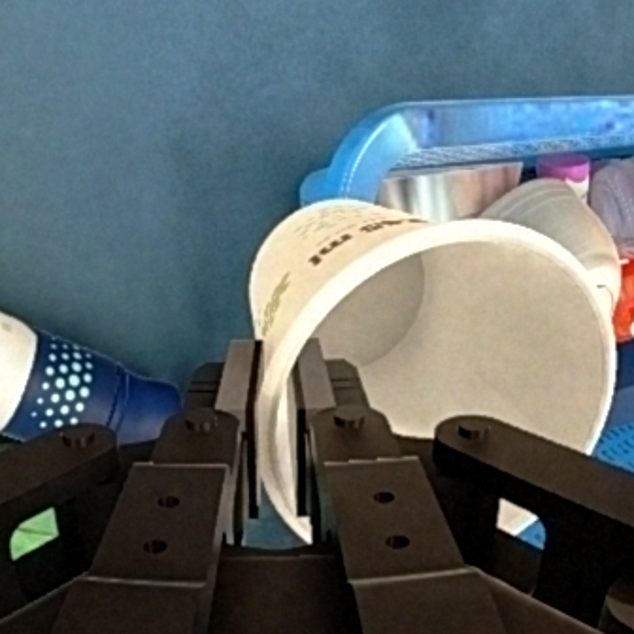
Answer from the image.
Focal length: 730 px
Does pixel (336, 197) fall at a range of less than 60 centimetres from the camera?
Yes
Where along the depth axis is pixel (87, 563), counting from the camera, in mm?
It's roughly 107 millimetres from the lens.
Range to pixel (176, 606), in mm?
I'd estimate 62 millimetres.
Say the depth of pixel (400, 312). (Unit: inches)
Pixel (400, 312) sits about 8.8 inches away.
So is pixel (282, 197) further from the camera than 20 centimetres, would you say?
Yes
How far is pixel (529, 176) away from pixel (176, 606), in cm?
It comes to 40.7 centimetres.
